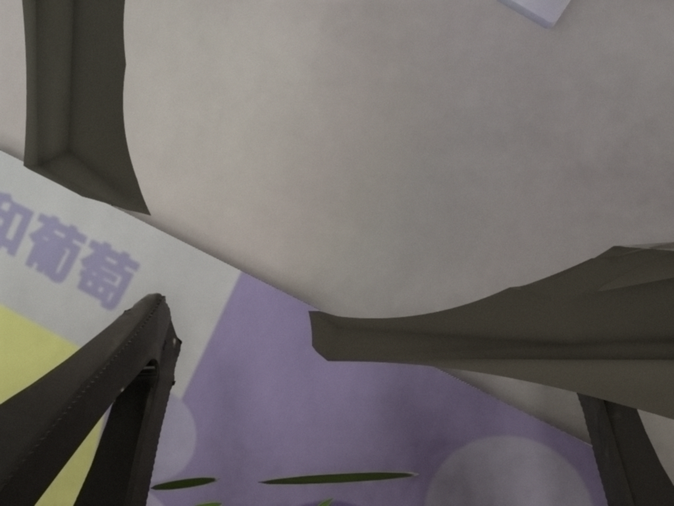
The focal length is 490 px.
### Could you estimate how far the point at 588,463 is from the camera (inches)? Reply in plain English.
It's roughly 5.5 inches from the lens.

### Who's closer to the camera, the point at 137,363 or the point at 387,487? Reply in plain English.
the point at 137,363

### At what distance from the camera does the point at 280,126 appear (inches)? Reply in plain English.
The point at 280,126 sits about 6.1 inches away.

